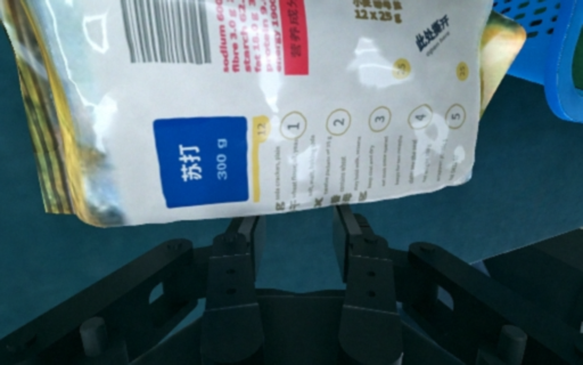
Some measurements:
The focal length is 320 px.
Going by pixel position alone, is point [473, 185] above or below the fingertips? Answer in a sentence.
In the photo, point [473, 185] is above the fingertips.
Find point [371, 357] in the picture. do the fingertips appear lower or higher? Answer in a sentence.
In the picture, the fingertips appear higher than point [371, 357].
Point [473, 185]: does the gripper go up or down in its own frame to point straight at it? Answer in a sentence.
Go down.
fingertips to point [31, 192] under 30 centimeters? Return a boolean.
True
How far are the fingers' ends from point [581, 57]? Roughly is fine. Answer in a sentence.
The gap is 19 centimeters.
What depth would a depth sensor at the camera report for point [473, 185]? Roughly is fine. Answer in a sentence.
Its depth is about 35 centimeters.
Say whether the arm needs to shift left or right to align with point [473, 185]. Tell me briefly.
Right.
